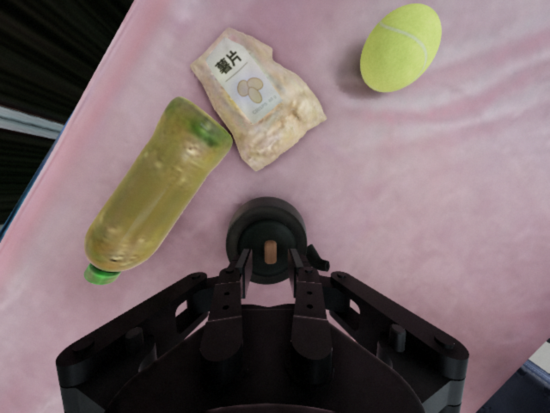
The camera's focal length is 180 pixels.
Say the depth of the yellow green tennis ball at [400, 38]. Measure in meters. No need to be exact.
0.15 m or so.

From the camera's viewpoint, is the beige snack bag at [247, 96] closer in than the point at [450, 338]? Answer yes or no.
no

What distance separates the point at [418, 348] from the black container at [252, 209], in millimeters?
My estimate is 144 mm.

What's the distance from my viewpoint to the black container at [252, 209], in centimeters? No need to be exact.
18 cm from the camera.

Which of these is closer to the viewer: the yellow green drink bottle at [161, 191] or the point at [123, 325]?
The nearer one is the point at [123, 325].

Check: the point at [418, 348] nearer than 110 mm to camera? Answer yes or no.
yes

